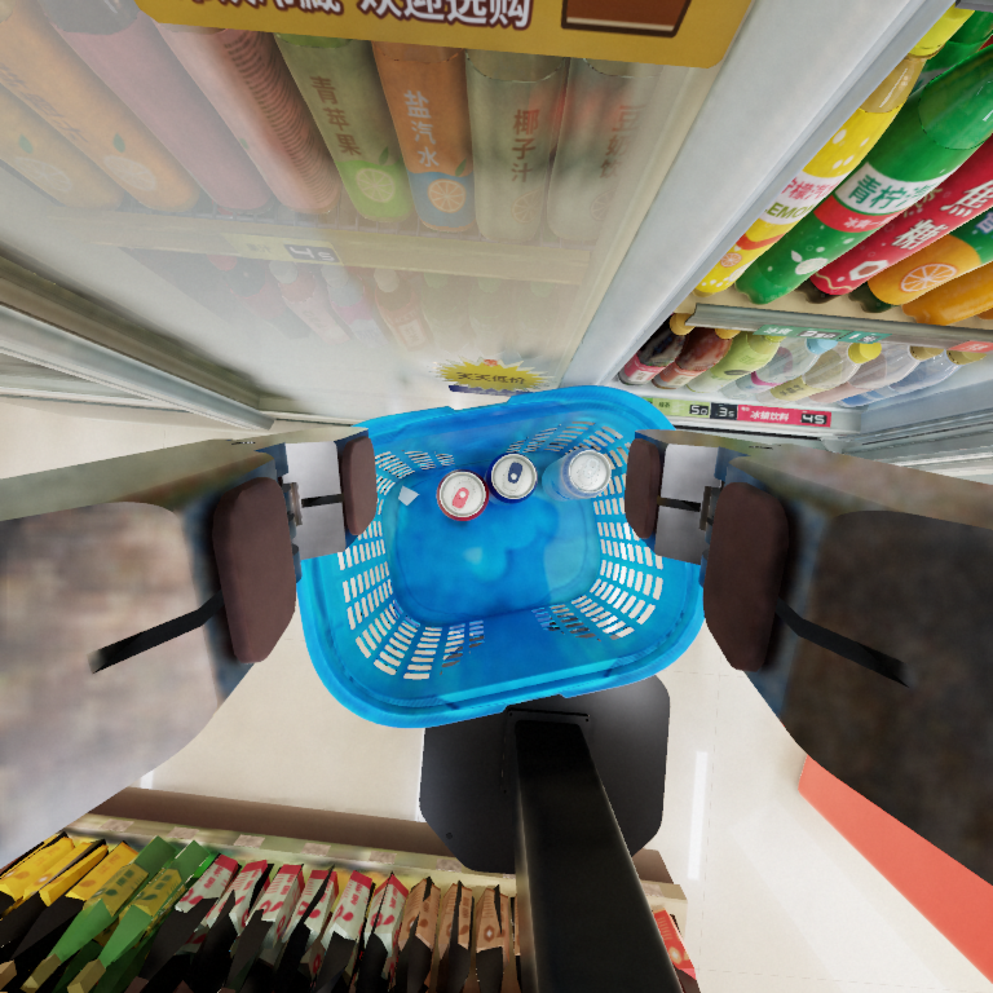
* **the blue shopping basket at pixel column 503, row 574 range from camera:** 645 mm.
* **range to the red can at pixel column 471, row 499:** 483 mm.
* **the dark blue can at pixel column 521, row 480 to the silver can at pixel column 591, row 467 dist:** 90 mm.
